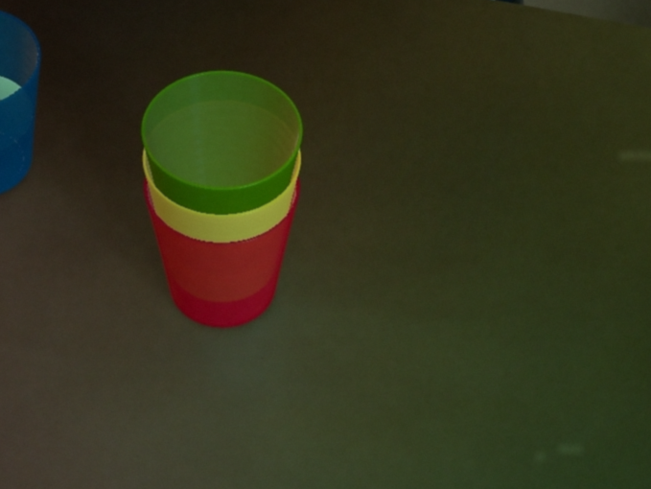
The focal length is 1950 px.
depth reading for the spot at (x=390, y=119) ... 112.1 centimetres
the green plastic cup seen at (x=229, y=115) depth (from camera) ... 98.2 centimetres
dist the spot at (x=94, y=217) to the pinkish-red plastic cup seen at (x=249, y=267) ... 13.1 centimetres
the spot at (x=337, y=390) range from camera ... 99.6 centimetres
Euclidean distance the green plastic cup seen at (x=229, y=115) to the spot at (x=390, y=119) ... 16.3 centimetres
